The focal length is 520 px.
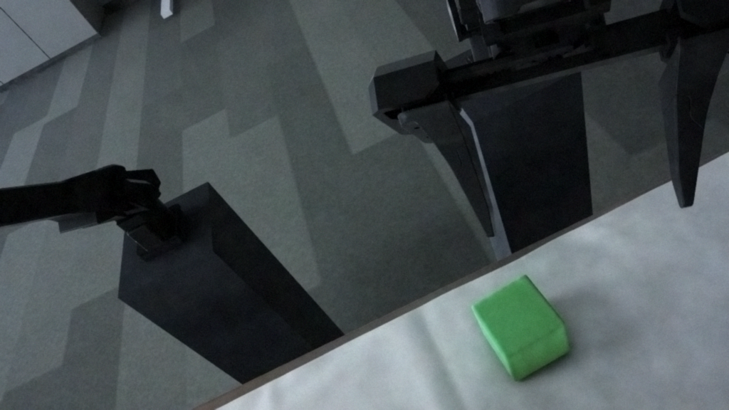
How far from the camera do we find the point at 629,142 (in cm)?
153.6

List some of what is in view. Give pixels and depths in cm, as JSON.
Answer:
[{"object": "green cube", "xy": [532, 341], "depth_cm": 44.2}]

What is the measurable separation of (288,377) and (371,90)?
1.326 ft

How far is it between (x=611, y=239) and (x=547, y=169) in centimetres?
19.7

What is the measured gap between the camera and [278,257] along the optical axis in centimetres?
177.5

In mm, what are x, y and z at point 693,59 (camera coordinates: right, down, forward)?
(143, -63, 224)

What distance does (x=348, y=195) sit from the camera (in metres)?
1.837

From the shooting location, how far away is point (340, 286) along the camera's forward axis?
1597mm

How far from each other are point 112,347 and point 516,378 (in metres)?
1.703

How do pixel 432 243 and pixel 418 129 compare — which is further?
pixel 432 243

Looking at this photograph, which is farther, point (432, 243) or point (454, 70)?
point (432, 243)

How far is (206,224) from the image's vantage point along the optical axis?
2.260ft

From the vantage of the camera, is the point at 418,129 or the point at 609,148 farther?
the point at 609,148

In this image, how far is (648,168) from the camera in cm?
145.6

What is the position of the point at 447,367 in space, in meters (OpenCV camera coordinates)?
(0.083, 0.163, 0.518)

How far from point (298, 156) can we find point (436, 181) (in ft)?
2.080

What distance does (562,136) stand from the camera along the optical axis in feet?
2.224

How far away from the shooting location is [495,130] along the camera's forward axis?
2.101 feet
